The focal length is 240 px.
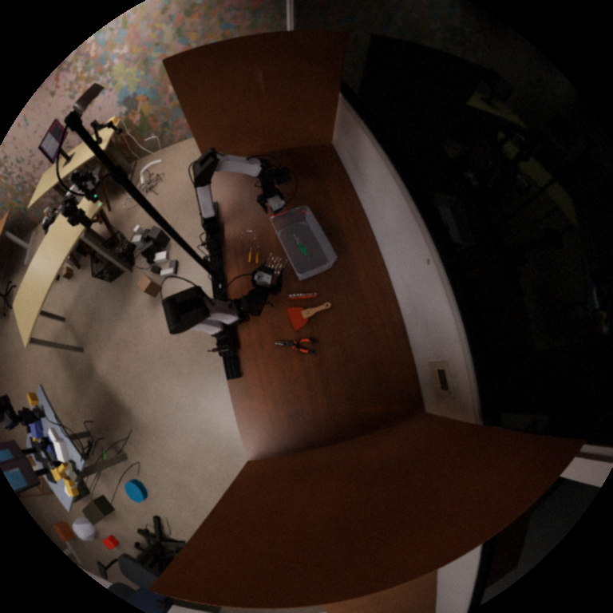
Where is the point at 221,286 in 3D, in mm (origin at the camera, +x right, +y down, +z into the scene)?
(-375, -86, 1005)

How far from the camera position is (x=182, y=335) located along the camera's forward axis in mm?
1699

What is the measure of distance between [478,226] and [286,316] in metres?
0.783

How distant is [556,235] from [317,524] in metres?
0.751

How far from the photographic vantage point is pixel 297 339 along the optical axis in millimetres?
961

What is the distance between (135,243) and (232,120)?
1479 mm

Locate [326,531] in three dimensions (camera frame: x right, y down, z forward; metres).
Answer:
(0.037, 0.425, 0.306)

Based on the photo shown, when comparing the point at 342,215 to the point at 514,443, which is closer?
the point at 514,443

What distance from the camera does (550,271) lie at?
30.5 cm

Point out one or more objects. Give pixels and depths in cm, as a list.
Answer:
- clear plastic container [305, 221]: 111.0 cm
- orange scraper [301, 314]: 98.7 cm

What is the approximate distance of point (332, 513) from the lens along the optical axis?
370 mm

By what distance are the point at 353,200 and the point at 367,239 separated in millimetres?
246

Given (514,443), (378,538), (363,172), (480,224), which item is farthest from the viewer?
(363,172)

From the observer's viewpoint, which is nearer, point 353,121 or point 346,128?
point 353,121

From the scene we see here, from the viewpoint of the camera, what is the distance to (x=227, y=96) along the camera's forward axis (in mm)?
789

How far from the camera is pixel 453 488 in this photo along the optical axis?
0.313m

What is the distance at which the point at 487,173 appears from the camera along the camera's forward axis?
401mm

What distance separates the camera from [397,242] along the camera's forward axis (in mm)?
898
